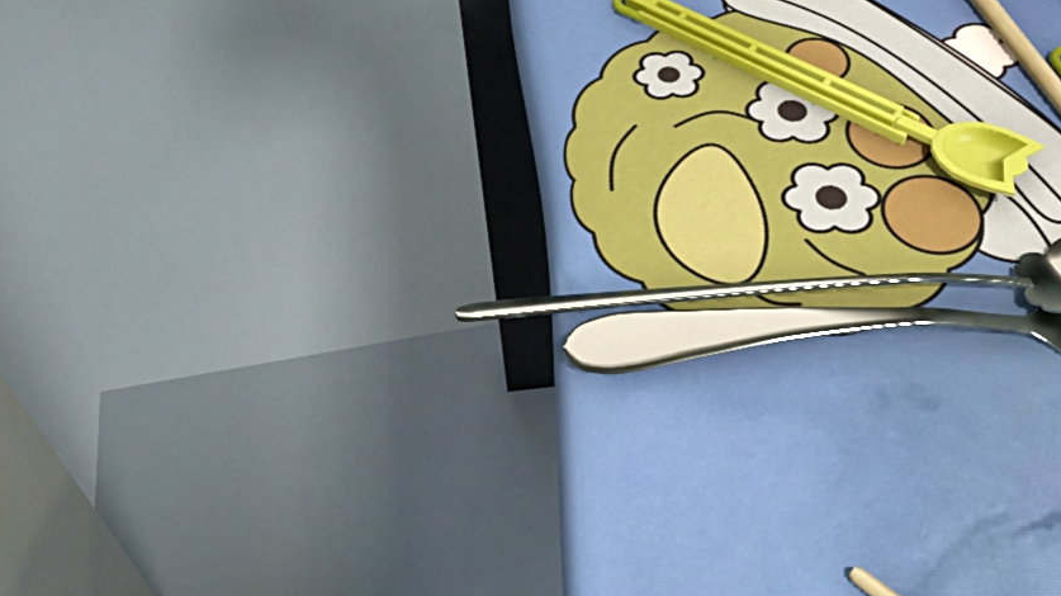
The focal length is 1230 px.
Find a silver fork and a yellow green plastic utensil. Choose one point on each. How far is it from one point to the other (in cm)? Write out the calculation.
Silver fork: pixel (686, 332), depth ≈ 32.5 cm
Yellow green plastic utensil: pixel (965, 160), depth ≈ 36.4 cm
Difference in the image plane ≈ 9.8 cm
Depth difference = 36.4 - 32.5 = 3.9 cm
Straight-line distance = √(difference in the image plane² + depth difference²) = √(9.8² + 3.9²) = 10.5 cm
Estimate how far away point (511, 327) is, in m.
0.841
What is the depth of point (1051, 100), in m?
0.378
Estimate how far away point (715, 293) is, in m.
0.333
